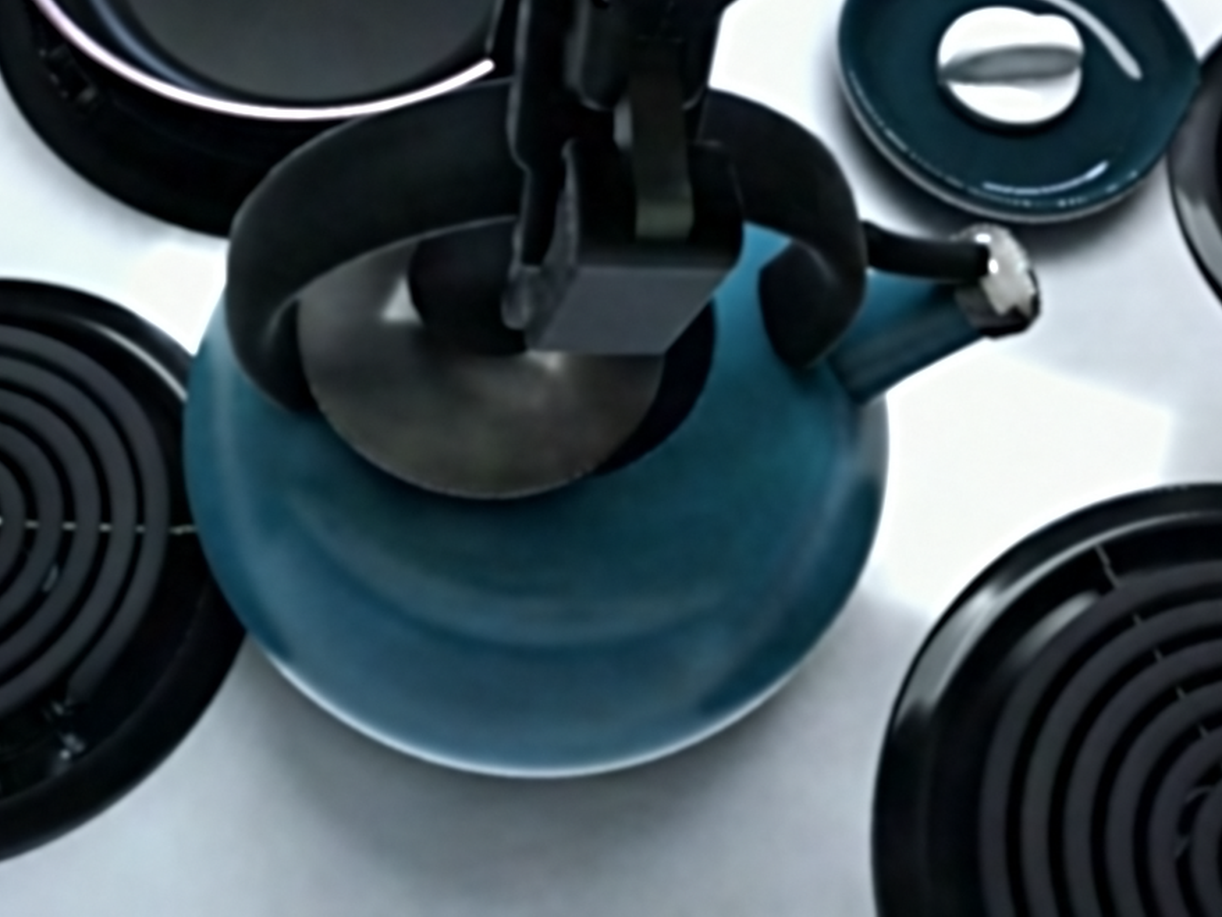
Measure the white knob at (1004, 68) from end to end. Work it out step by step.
Real span ≈ 5.1 cm
Endpoints: (938, 58), (1078, 81)
Span in pixels = sqrt((1078 - 938)^2 + (81 - 58)^2) = 142 px
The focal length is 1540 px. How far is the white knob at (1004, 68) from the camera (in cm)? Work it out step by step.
Distance from the camera = focal length * real span / span in pixels = 1540 * 5.1 / 142 = 55.3 cm
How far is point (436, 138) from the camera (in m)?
0.320
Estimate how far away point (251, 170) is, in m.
0.548
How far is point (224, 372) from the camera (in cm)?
41.7
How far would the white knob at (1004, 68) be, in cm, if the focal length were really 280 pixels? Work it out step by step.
Distance from the camera = focal length * real span / span in pixels = 280 * 5.1 / 142 = 10.1 cm
